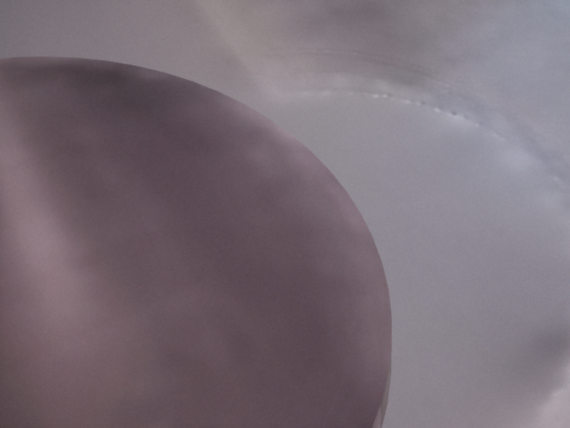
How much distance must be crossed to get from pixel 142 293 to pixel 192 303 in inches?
1.00

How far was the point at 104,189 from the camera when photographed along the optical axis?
24.66 inches

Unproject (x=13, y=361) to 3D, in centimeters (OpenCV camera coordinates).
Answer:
(-12.7, 6.9, 54.8)

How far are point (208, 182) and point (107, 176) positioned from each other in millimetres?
55

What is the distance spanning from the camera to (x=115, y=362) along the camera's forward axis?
554 mm

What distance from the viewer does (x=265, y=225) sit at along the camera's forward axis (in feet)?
2.043

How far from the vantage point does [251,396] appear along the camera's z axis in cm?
55.1

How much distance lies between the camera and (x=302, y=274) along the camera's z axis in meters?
0.603

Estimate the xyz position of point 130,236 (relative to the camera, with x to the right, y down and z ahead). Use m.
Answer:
(-0.080, 0.012, 0.606)

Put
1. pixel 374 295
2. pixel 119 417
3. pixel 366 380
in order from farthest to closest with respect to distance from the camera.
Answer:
pixel 374 295, pixel 366 380, pixel 119 417

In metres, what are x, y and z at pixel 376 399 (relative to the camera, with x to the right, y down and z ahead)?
(0.045, 0.090, 0.567)

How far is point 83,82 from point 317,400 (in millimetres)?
250

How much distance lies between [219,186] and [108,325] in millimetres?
111

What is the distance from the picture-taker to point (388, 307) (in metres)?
0.606

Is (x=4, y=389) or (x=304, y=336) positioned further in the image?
(x=304, y=336)

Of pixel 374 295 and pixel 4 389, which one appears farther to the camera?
pixel 374 295

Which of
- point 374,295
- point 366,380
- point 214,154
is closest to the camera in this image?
point 366,380

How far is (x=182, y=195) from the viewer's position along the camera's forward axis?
630 mm

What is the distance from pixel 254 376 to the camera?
0.558 metres

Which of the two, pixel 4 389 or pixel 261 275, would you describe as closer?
pixel 4 389

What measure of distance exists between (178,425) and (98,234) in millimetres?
120

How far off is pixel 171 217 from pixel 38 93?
12.2 centimetres

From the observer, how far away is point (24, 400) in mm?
535
